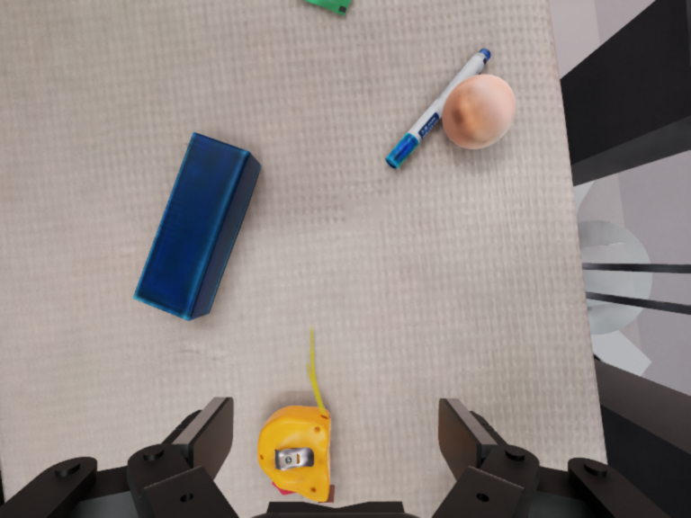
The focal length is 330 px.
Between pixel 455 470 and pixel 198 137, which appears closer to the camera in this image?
pixel 455 470

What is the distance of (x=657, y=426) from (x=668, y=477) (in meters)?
0.06

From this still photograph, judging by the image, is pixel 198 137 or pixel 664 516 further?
pixel 198 137

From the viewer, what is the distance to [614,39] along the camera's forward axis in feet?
1.36

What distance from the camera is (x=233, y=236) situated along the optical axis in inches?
12.21

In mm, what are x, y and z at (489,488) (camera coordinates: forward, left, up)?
(71, -32, -50)

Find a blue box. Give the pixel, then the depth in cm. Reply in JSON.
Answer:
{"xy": [180, 263], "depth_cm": 28.0}

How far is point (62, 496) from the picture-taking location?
0.07 m

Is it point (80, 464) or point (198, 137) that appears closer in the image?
point (80, 464)

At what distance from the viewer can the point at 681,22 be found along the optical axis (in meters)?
0.34

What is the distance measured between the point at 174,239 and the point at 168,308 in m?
0.06

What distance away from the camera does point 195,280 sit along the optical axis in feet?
0.92

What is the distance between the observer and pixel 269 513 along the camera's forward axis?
0.235ft

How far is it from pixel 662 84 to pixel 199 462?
1.757ft

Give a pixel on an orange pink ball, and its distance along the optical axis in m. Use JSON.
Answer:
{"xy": [472, 111], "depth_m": 0.269}

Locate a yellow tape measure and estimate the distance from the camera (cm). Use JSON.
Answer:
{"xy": [291, 469], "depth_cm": 28.7}

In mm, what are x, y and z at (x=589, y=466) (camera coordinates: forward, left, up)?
(85, -64, -54)

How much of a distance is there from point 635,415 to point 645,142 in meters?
0.36

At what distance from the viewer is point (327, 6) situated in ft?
1.05

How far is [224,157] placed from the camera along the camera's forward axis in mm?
280
